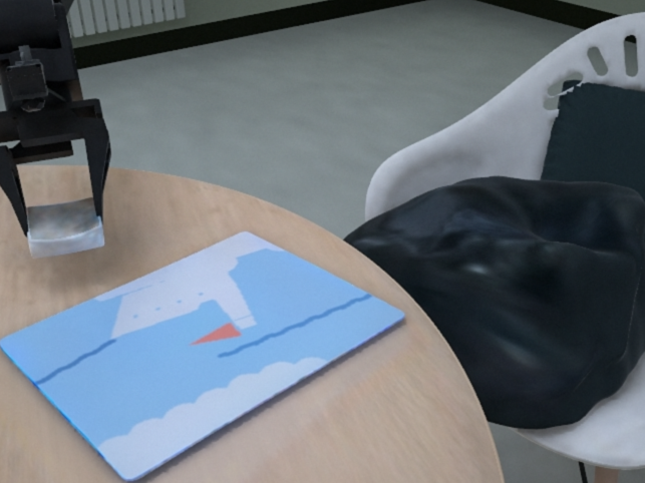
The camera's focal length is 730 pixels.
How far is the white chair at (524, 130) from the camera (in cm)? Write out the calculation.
Actual size ~ 13.9 cm
Edge pixels: (499, 93), (544, 161)
Size in the image = sqrt((544 - 499)**2 + (161 - 93)**2) = 82 px
Depth = focal length * actual size / size in the image = 730 * 13.9 / 82 = 123.7 cm
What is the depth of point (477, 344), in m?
0.885
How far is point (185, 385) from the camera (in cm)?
52.3
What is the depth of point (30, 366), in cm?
54.8
